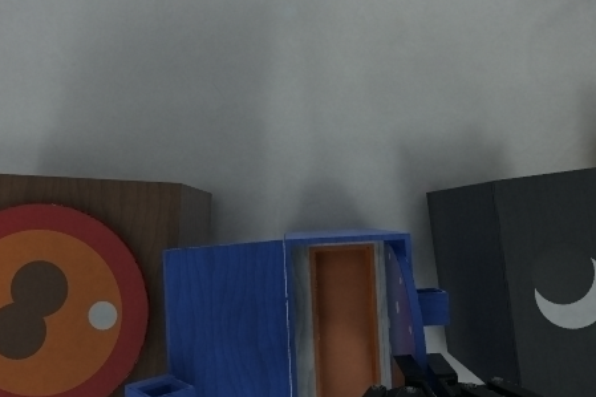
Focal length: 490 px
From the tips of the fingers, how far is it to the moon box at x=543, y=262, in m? Around 0.073 m, I'd say.
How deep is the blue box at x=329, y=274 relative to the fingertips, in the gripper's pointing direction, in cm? The blue box at x=329, y=274: 4.3 cm.
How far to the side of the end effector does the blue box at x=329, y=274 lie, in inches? Something like 1.2 in to the left.
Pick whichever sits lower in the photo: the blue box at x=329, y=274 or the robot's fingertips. In the photo, the robot's fingertips appear lower than the blue box at x=329, y=274.
